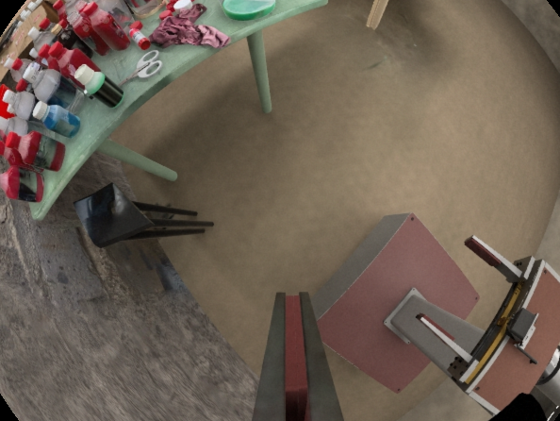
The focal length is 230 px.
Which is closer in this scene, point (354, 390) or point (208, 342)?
point (208, 342)

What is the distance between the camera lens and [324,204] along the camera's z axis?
107.5 cm

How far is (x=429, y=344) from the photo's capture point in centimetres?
47.8

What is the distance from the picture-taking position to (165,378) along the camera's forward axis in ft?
1.735

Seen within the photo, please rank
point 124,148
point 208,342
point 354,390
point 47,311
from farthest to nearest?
1. point 354,390
2. point 208,342
3. point 124,148
4. point 47,311

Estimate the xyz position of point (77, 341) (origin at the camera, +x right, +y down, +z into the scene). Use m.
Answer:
(-0.501, 0.315, 0.351)

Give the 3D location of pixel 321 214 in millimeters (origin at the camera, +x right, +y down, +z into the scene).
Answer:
(191, 20, 1072)

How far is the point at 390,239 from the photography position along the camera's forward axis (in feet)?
2.488

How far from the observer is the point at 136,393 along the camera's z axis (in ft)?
1.297

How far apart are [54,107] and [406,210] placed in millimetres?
1367

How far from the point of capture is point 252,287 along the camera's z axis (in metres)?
1.059

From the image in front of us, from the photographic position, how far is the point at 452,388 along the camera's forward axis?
873 mm

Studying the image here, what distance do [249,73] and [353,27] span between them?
777mm

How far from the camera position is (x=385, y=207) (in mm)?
1066

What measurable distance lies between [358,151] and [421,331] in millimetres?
856

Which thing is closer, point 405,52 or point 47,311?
point 47,311

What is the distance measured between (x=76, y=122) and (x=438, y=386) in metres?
2.124

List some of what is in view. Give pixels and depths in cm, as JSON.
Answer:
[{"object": "black stool", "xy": [106, 210], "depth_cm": 44.6}, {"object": "scissors", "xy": [141, 75], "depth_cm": 35.4}, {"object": "pink rag", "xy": [177, 25], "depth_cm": 33.1}]
